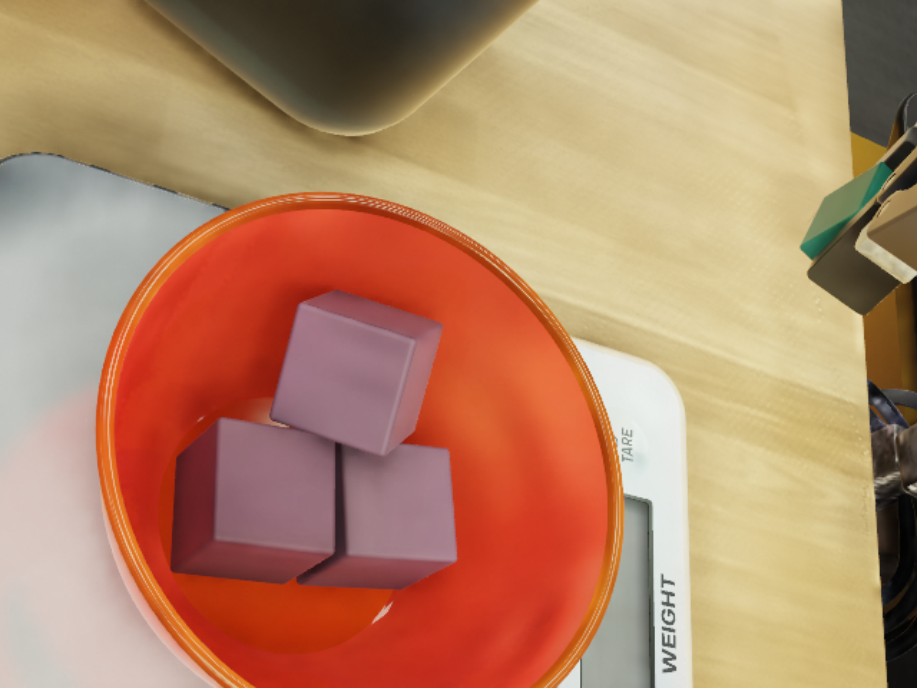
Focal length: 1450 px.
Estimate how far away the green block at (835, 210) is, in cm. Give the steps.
Actual size ≈ 3.4 cm
Edge pixels: (799, 248), (884, 161)
Size in the image = √((884 - 799)² + (248 - 161)²) = 122 px
Depth = focal length × actual size / size in the image = 1450 × 3.4 / 122 = 40.4 cm
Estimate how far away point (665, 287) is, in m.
0.45
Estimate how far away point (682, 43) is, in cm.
49.5
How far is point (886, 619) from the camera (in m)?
0.48
